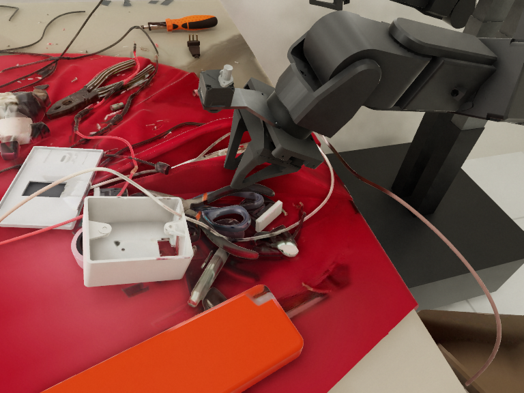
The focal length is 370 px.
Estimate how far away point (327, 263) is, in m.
0.430
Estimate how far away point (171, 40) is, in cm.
81.5
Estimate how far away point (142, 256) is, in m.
0.397
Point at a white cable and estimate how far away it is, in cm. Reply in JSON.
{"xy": [110, 181], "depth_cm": 46.4}
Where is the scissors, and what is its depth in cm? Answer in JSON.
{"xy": [206, 213], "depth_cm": 43.9}
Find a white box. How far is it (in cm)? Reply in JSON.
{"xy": [114, 223], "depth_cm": 41.1}
